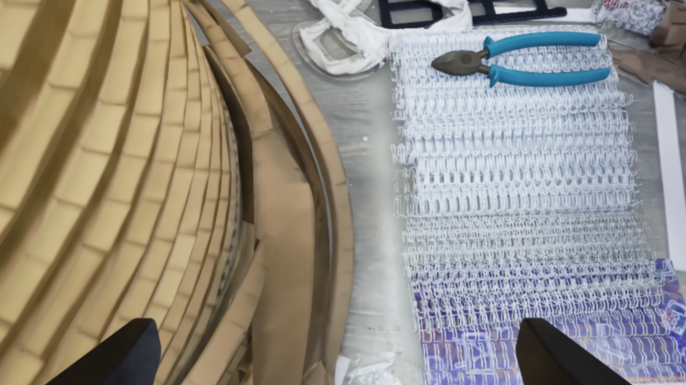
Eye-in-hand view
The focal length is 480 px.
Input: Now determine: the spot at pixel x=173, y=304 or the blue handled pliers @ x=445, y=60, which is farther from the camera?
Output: The blue handled pliers @ x=445, y=60.
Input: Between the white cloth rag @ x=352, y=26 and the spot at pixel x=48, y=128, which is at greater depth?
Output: The white cloth rag @ x=352, y=26.
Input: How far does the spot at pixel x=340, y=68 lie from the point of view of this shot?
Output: About 45.6 centimeters.
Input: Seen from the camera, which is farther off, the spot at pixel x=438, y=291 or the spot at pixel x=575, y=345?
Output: The spot at pixel x=438, y=291.
